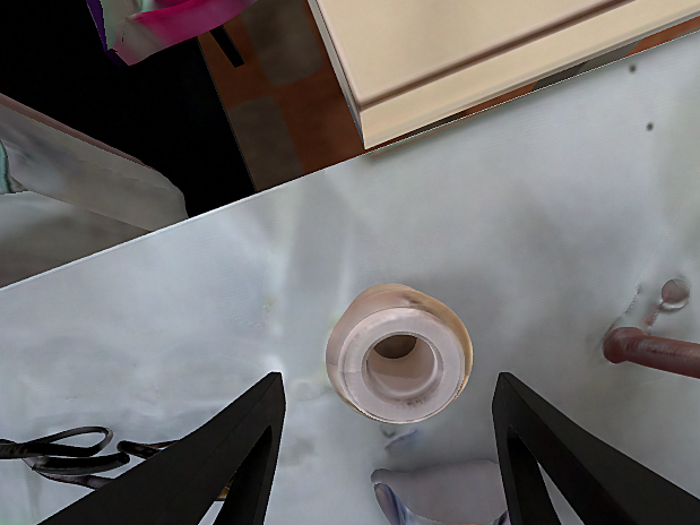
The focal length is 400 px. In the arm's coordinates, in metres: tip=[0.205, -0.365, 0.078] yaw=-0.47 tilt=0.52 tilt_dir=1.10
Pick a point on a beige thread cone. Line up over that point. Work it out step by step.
Beige thread cone: pixel (398, 346)
Going straight down, the gripper lands at: (386, 343)
Offset right in the image ≈ 0.004 m
Offset up in the image ≈ 0.009 m
Image right, in the arm's axes = (cos(yaw), sin(yaw)) = (cos(-0.47), sin(-0.47)) = (0.892, -0.453)
Image up, in the arm's axes = (-sin(yaw), cos(yaw)) = (0.453, 0.892)
Move = offset right × image right + offset up × image up = 0.004 × (0.892, -0.453) + 0.009 × (0.453, 0.892) = (0.008, 0.006) m
Target = tip + move = (0.205, -0.365) + (0.008, 0.006) = (0.213, -0.359) m
Distance to move = √(0.008² + 0.006²) = 0.010 m
Lined up before the move (within 0.02 m)? 0.010 < 0.02, so yes
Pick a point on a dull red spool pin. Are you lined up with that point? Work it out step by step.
Dull red spool pin: pixel (634, 351)
Going straight down, the gripper lands at: (386, 343)
Offset right in the image ≈ 0.114 m
Offset up in the image ≈ 0.002 m
Image right, in the arm's axes = (cos(yaw), sin(yaw)) = (cos(-0.47), sin(-0.47)) = (0.892, -0.453)
Image up, in the arm's axes = (-sin(yaw), cos(yaw)) = (0.453, 0.892)
Move = offset right × image right + offset up × image up = 0.114 × (0.892, -0.453) + 0.002 × (0.453, 0.892) = (0.103, -0.050) m
Target = tip + move = (0.205, -0.365) + (0.103, -0.050) = (0.308, -0.415) m
Distance to move = √(0.103² + (-0.050)²) = 0.114 m
Lined up (within 0.02 m)? 0.114 ≥ 0.02, so no
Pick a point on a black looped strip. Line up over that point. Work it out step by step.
Black looped strip: pixel (62, 467)
Going straight down, the gripper lands at: (386, 343)
Offset right in the image ≈ -0.131 m
Offset up in the image ≈ -0.047 m
Image right, in the arm's axes = (cos(yaw), sin(yaw)) = (cos(-0.47), sin(-0.47)) = (0.892, -0.453)
Image up, in the arm's axes = (-sin(yaw), cos(yaw)) = (0.453, 0.892)
Move = offset right × image right + offset up × image up = -0.131 × (0.892, -0.453) + (-0.047) × (0.453, 0.892) = (-0.138, 0.017) m
Target = tip + move = (0.205, -0.365) + (-0.138, 0.017) = (0.067, -0.348) m
Distance to move = √((-0.138)² + 0.017²) = 0.139 m
Lined up before the move (within 0.02 m)? 0.139 ≥ 0.02, so no
